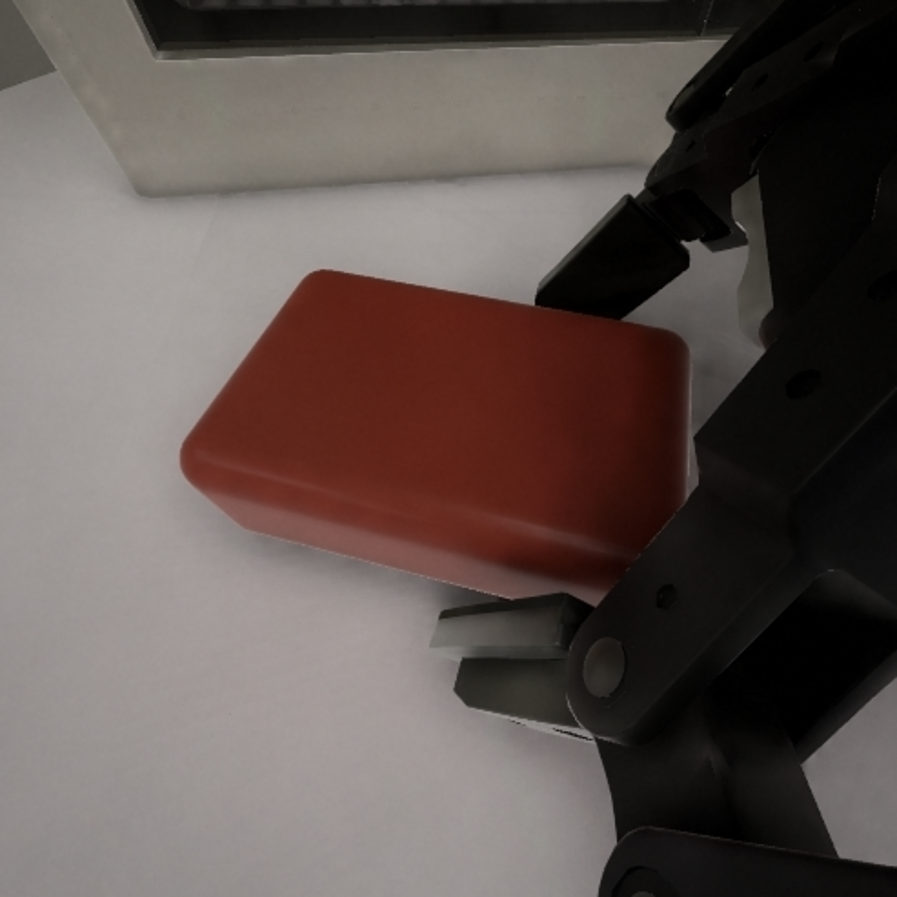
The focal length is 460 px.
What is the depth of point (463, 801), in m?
0.087
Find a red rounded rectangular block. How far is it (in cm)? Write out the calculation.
Pixel: (381, 410)
Opposite edges: (214, 397), (687, 481)
Size in the image = sqrt((687 - 214)^2 + (481 - 397)^2) = 480 px
Actual size ≈ 9.4 cm
Depth = focal length * actual size / size in the image = 460 * 9.4 / 480 = 9.0 cm
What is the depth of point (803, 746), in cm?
4.6
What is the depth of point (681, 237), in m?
0.108
